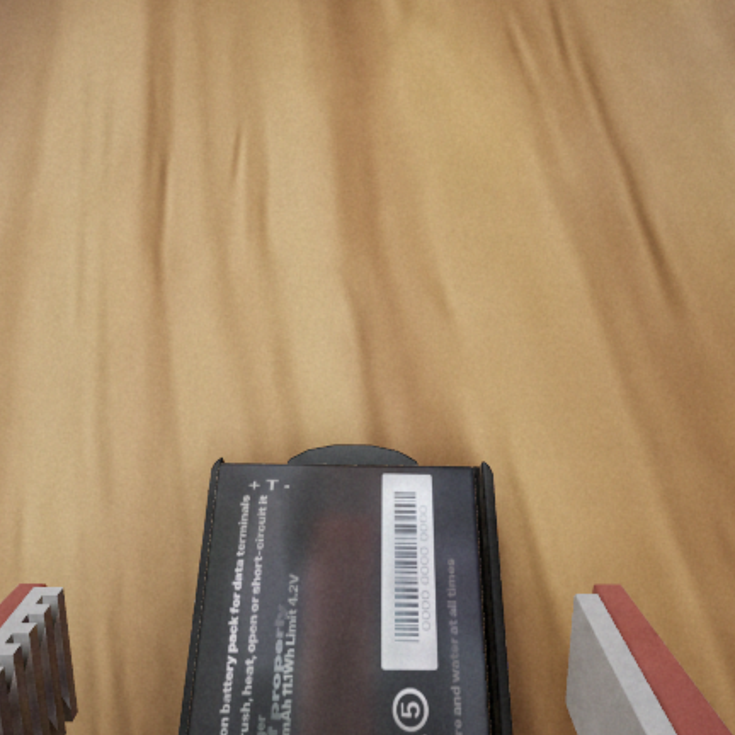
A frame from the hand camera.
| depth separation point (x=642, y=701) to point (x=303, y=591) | 46mm |
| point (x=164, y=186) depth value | 194mm |
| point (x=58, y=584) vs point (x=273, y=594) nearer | Point (x=273, y=594) |
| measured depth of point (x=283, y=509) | 128mm |
